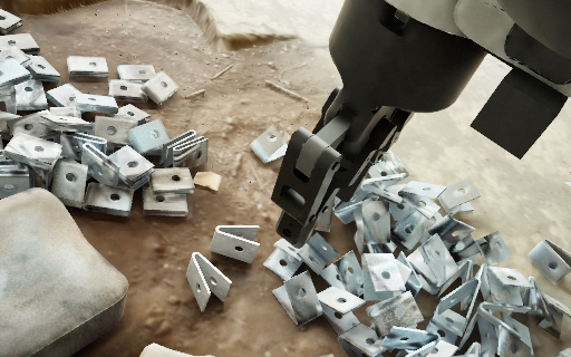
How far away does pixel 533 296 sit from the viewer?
0.551 metres

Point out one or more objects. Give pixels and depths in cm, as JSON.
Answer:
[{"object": "grey metal bracket", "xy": [195, 277], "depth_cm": 47.8}, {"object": "closed bracket", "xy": [22, 152], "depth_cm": 49.0}, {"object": "open bracket", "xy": [303, 305], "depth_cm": 49.7}]

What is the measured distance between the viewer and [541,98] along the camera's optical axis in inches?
8.69

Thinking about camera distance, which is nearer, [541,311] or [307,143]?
[307,143]

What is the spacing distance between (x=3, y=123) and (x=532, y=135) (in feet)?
1.625

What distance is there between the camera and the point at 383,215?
1.817ft

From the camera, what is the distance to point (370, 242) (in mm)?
548

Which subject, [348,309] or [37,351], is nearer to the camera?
[37,351]

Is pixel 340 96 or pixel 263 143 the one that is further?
pixel 263 143

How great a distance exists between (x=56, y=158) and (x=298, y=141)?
1.055 ft

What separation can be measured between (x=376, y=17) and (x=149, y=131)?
0.374 m

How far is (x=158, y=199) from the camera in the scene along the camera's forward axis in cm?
54.7

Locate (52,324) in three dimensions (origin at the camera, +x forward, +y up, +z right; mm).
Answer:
(385, -101, -161)

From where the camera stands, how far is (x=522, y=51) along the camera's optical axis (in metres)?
0.224

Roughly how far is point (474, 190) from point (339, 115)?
398mm

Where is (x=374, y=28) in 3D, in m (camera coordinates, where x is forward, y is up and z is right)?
(0.252, 0.068, 0.040)

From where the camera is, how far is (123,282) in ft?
1.396

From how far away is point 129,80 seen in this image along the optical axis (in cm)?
65.3
